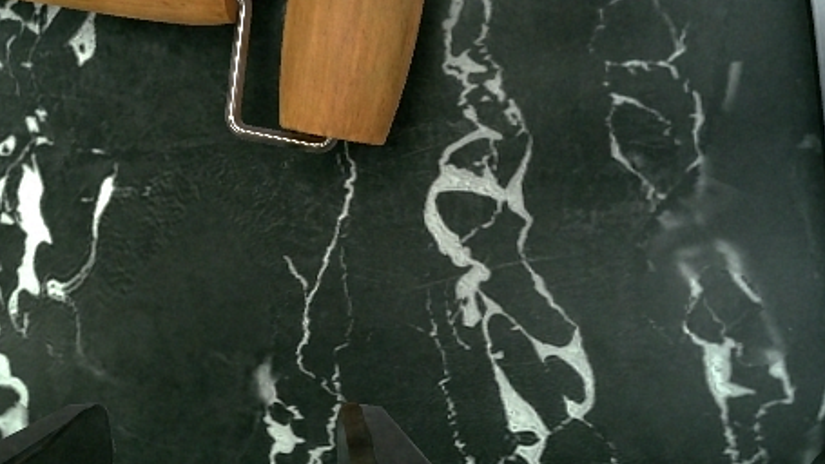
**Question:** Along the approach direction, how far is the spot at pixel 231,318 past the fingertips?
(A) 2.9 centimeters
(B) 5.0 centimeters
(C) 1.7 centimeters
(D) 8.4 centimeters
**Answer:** (D) 8.4 centimeters

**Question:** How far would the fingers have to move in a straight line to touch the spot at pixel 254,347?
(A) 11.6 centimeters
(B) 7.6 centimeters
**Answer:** (A) 11.6 centimeters

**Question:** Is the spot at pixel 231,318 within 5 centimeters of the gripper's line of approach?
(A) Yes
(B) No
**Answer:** (B) No

